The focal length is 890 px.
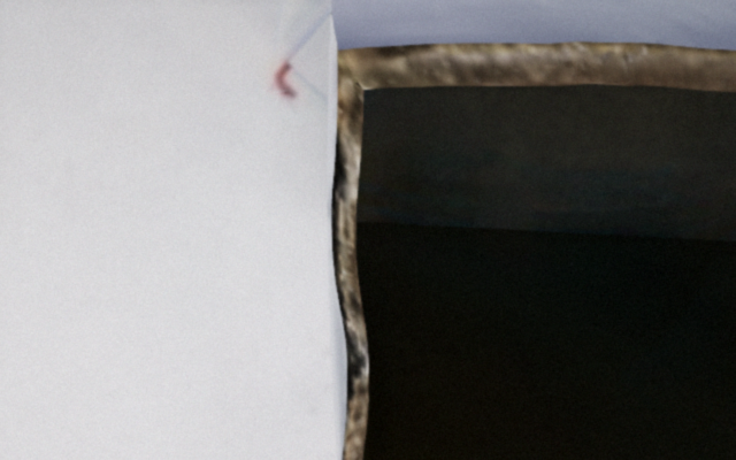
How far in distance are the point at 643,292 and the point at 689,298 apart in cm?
1.3

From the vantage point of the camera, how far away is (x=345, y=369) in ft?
0.416

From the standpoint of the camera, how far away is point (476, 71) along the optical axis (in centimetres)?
10.1

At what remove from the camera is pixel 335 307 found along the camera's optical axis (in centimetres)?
13.1

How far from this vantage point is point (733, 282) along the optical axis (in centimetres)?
26.5

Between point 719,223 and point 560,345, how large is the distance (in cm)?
9.2

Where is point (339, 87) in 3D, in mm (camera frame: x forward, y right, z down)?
(105, -3, -17)

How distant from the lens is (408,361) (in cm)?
20.7

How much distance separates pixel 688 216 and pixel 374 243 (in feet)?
0.334

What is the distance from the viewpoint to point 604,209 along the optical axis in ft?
0.924

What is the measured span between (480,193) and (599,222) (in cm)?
4.0

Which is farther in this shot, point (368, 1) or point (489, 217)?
point (489, 217)

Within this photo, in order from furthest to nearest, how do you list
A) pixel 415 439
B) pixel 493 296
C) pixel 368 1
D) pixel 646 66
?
pixel 493 296 > pixel 415 439 > pixel 368 1 > pixel 646 66

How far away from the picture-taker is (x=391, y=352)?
0.210 meters

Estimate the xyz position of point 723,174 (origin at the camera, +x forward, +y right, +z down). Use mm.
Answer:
(278, 111, -17)

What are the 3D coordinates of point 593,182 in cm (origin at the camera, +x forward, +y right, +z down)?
(27.8, 7.1, -1.5)

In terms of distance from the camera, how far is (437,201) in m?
0.279

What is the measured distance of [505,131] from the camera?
0.887 ft

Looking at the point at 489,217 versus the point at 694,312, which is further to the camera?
the point at 489,217

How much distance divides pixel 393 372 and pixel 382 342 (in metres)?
0.014

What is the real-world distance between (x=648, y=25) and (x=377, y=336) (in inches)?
4.86

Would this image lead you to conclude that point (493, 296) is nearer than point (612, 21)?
No

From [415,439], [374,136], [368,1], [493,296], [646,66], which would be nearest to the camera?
[646,66]
